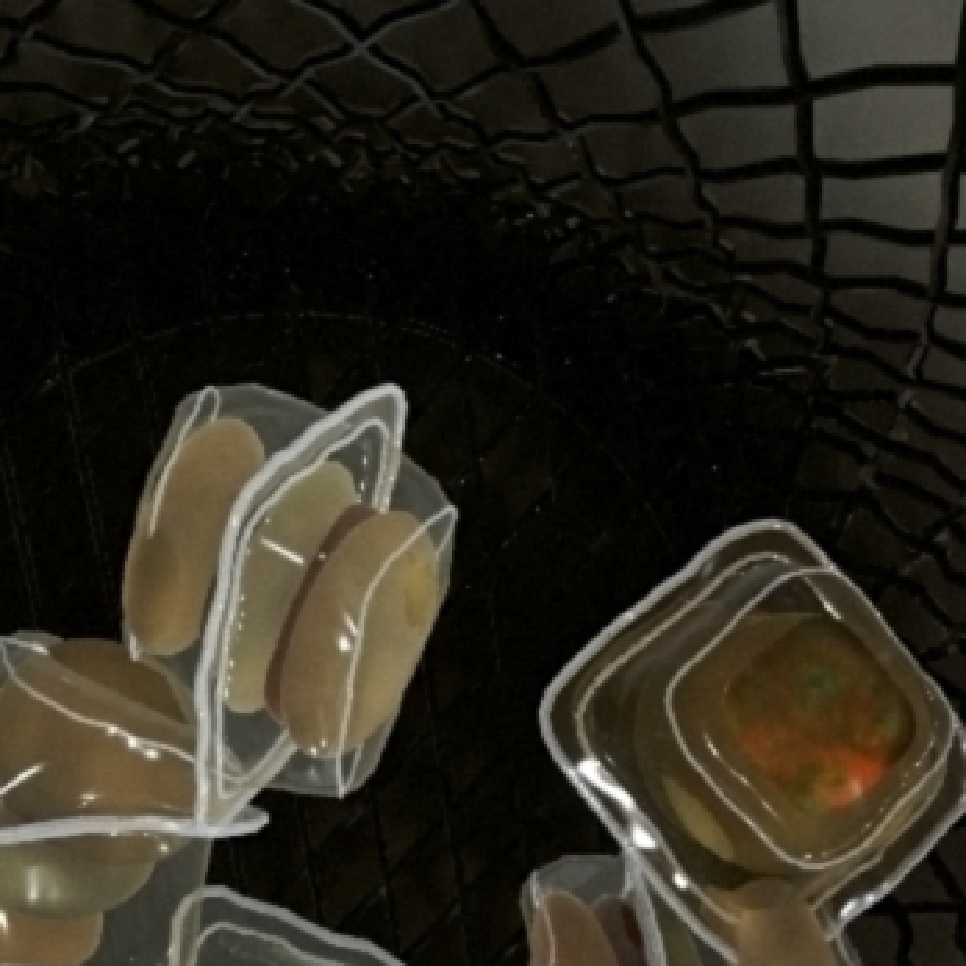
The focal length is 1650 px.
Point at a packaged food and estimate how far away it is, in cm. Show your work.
Position in the image: (778, 667)
Endpoints: (644, 598), (884, 896)
Apparent size = sqrt((884 - 644)**2 + (896 - 598)**2) = 383 px
Physical size ~ 4.0 cm
Depth = focal length * physical size / apparent size = 1650 * 4.0 / 383 = 17.2 cm
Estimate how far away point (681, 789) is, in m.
0.163
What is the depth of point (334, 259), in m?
0.180
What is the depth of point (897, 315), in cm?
18.1
